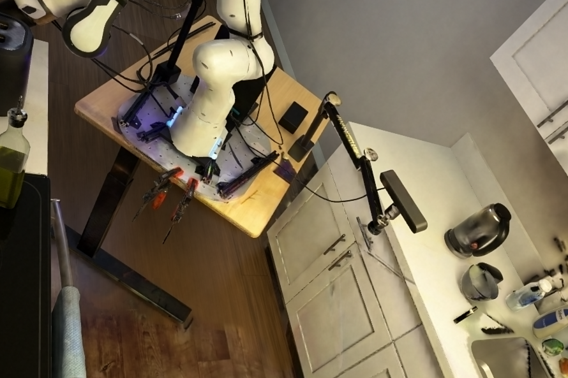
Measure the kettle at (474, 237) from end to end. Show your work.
True size: about 25.1 cm
Edges: (451, 252), (511, 214)
Size in the image = sqrt((511 - 451)^2 + (252 - 214)^2) = 71 px
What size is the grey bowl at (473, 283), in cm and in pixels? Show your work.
True size: about 13.4 cm
Edges: (465, 272), (492, 299)
Size in the image = sqrt((492 - 465)^2 + (299 - 272)^2) = 38 px
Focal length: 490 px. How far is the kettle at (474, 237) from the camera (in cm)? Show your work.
Distance from the camera = focal length * true size / size in the image = 490 * 25.1 / 71 = 173.2 cm
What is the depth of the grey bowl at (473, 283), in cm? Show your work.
Distance from the camera = focal length * true size / size in the image = 490 * 13.4 / 38 = 172.8 cm
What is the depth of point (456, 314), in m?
1.664
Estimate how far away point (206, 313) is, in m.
2.230
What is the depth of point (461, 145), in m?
2.319
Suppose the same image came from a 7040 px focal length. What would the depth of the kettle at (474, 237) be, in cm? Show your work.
Distance from the camera = focal length * true size / size in the image = 7040 * 25.1 / 71 = 2488.8 cm
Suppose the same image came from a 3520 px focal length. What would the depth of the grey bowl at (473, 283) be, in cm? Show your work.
Distance from the camera = focal length * true size / size in the image = 3520 * 13.4 / 38 = 1241.3 cm
